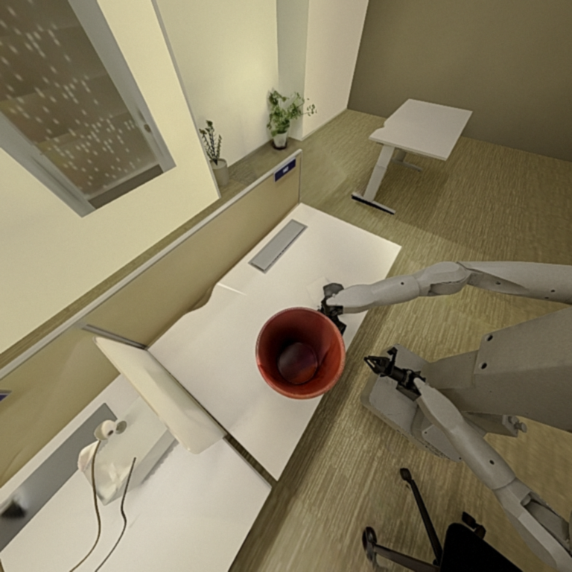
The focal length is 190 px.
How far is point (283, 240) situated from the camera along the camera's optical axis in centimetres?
128.5

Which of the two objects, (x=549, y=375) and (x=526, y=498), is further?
(x=526, y=498)

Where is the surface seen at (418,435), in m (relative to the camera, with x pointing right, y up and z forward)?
(0.775, -0.871, 1.098)

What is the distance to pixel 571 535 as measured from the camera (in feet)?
1.48

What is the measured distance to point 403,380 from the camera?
2.626 feet

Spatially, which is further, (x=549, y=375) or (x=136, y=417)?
(x=136, y=417)

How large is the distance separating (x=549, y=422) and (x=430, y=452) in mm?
805

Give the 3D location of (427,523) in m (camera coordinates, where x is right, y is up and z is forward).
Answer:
(0.784, -1.317, 1.046)

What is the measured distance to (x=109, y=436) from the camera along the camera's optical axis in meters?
0.59

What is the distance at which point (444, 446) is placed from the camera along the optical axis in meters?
1.03

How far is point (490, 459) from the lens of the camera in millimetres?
599

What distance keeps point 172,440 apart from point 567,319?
4.280ft

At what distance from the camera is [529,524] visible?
51.7 cm

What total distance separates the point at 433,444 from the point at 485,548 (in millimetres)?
341

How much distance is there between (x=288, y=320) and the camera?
769 mm

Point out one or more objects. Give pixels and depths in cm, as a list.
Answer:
- swivel chair (476, 555): 78.4 cm
- grey cable flap lid (285, 240): 128.5 cm
- red wastebasket (299, 349): 91.7 cm

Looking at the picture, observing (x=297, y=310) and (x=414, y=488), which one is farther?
(x=414, y=488)

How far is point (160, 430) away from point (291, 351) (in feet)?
1.83
